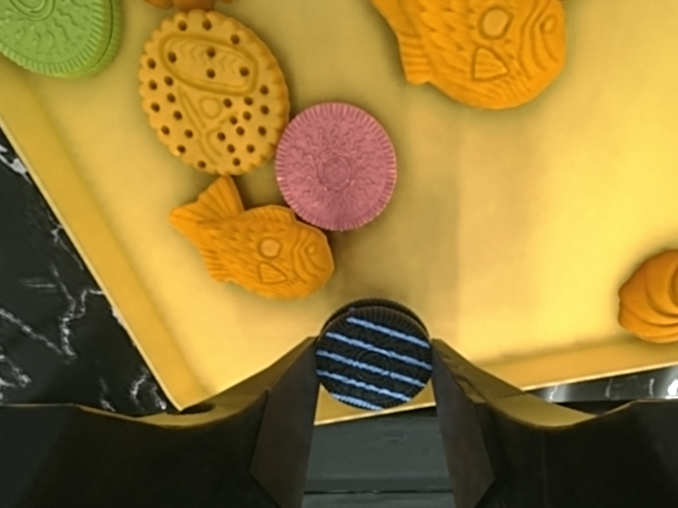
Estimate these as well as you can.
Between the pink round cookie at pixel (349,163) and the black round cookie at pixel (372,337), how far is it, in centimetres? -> 6.4 centimetres.
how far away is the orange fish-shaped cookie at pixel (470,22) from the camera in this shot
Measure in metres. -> 0.113 metres.
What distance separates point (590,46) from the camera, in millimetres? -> 124 millimetres.
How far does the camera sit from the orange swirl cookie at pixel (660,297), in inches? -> 5.1 inches.
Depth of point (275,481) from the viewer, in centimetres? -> 8.9 centimetres.
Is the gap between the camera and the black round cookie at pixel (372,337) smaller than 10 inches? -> Yep.
